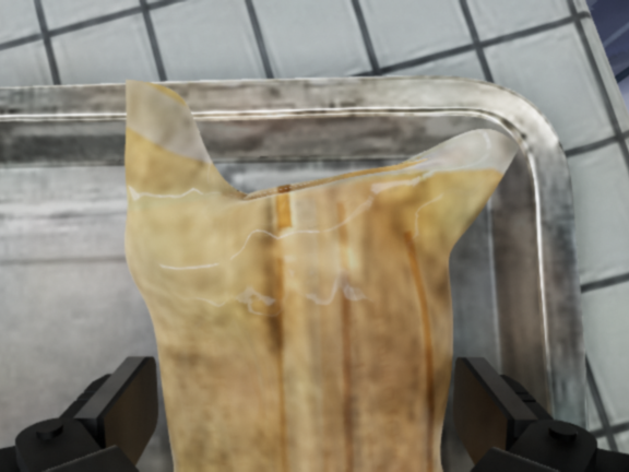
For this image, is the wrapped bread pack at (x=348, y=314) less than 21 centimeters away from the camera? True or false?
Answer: True
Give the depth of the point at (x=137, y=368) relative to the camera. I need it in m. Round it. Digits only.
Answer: 0.13
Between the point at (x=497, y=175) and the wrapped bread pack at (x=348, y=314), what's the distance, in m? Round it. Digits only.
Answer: 0.05
